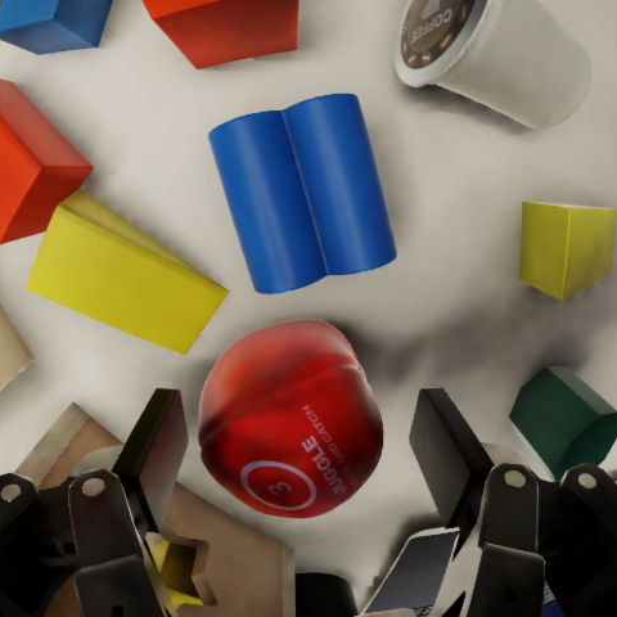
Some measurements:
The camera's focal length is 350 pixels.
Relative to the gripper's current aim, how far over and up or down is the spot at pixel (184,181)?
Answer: You'd go 3.6 cm left and 6.8 cm up.
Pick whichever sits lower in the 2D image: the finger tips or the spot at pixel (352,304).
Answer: The finger tips are lower in the 2D image.
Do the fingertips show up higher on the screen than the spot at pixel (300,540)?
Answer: Yes.
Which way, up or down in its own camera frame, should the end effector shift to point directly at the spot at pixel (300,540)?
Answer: Should be down.
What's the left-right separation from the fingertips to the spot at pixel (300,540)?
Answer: About 0.3 cm right, I think.
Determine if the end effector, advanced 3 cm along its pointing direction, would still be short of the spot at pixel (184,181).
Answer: No
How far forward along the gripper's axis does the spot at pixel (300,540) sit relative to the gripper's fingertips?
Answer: About 1.6 cm.
